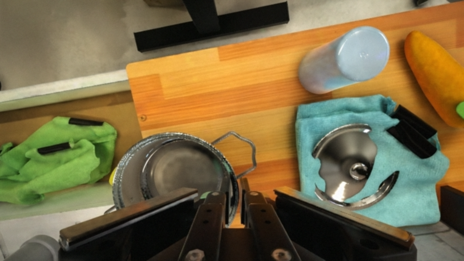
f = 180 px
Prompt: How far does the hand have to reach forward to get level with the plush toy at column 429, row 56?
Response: The plush toy is 0.9 in ahead.

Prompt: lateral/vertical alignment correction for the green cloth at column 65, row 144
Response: I'd say 10.3 in to the left and 0.9 in up.

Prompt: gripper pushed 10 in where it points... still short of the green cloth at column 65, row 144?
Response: No.

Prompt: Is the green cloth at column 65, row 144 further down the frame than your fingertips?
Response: No.

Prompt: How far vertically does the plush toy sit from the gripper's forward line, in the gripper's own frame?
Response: 4.7 in up relative to the gripper axis.

